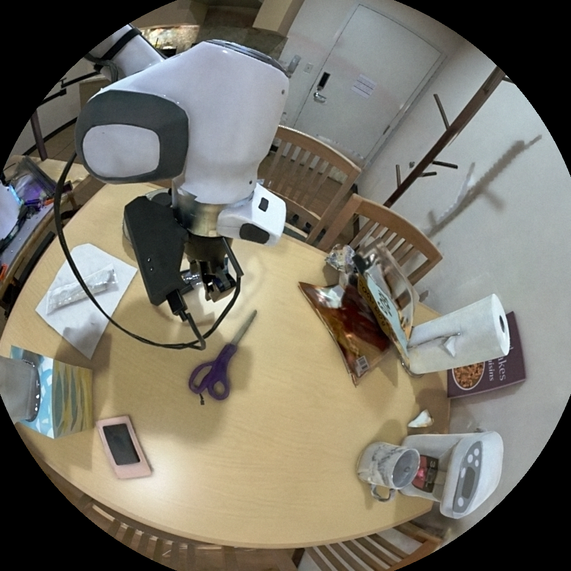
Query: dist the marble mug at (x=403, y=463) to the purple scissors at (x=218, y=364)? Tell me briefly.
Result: Approximately 18.2 in.
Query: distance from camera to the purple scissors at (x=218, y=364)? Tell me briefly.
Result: Maybe 13.3 in.
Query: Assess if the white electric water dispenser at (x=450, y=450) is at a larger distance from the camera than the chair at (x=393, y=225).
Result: No
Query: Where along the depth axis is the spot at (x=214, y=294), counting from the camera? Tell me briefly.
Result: 11.3 in.
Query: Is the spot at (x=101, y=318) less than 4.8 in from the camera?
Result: No
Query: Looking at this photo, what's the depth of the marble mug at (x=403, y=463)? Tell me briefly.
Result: Somewhere near 11.6 in.
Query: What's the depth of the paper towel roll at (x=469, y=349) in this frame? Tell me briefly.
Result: Close to 12.3 in.
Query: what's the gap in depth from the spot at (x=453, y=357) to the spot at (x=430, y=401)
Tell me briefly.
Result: The spot at (x=430, y=401) sits 4.7 in further back.
